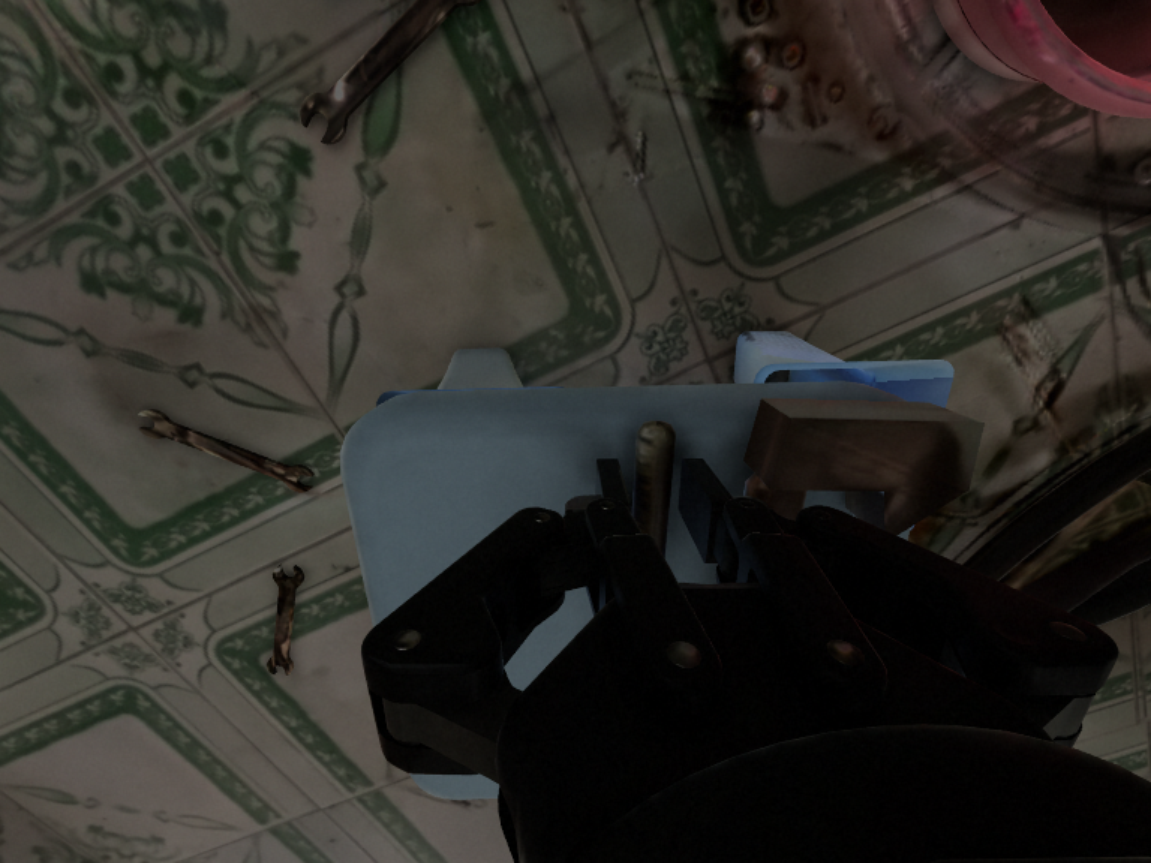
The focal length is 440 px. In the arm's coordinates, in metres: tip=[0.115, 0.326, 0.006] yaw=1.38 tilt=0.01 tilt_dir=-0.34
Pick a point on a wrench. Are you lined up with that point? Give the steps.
Wrench: pixel (349, 90)
Where the gripper would land: (644, 472)
Offset right in the image ~ -0.171 m
Offset up in the image ~ 0.185 m
Image right, in the arm's axes = (cos(yaw), sin(yaw)) = (cos(1.38), sin(1.38)) = (0.190, 0.982)
Image up, in the arm's axes = (-sin(yaw), cos(yaw)) = (-0.982, 0.190)
Move = offset right * image right + offset up * image up = -0.171 * (0.190, 0.982) + 0.185 * (-0.982, 0.190) = (-0.214, -0.133) m
Target = tip + move = (0.115, 0.326) + (-0.214, -0.133) = (-0.099, 0.193) m
Length of the move = sqrt((-0.214)**2 + (-0.133)**2) = 0.252 m
Lined up (within 0.02 m)? 0.252 >= 0.02, so no
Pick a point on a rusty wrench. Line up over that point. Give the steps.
Rusty wrench: pixel (168, 427)
Where the gripper would land: (644, 472)
Offset right in the image ~ -0.346 m
Offset up in the image ~ -0.042 m, ignoring height (the point only appears above the landing spot because of the viewpoint)
Image right, in the arm's axes = (cos(yaw), sin(yaw)) = (cos(1.38), sin(1.38)) = (0.190, 0.982)
Image up, in the arm's axes = (-sin(yaw), cos(yaw)) = (-0.982, 0.190)
Move = offset right * image right + offset up * image up = -0.346 * (0.190, 0.982) + (-0.042) * (-0.982, 0.190) = (-0.024, -0.348) m
Target = tip + move = (0.115, 0.326) + (-0.024, -0.348) = (0.091, -0.022) m
Length of the move = sqrt((-0.024)**2 + (-0.348)**2) = 0.349 m
Already lined up (within 0.02 m)? 0.349 >= 0.02, so no
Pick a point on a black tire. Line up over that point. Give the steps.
Black tire: pixel (1097, 483)
Where the gripper would land: (644, 472)
Offset right in the image ~ 0.379 m
Offset up in the image ~ -0.068 m
Image right, in the arm's axes = (cos(yaw), sin(yaw)) = (cos(1.38), sin(1.38)) = (0.190, 0.982)
Image up, in the arm's axes = (-sin(yaw), cos(yaw)) = (-0.982, 0.190)
Move = offset right * image right + offset up * image up = 0.379 * (0.190, 0.982) + (-0.068) * (-0.982, 0.190) = (0.139, 0.359) m
Target = tip + move = (0.115, 0.326) + (0.139, 0.359) = (0.254, 0.685) m
Length of the move = sqrt(0.139**2 + 0.359**2) = 0.385 m
Already lined up (within 0.02 m)? 0.385 >= 0.02, so no
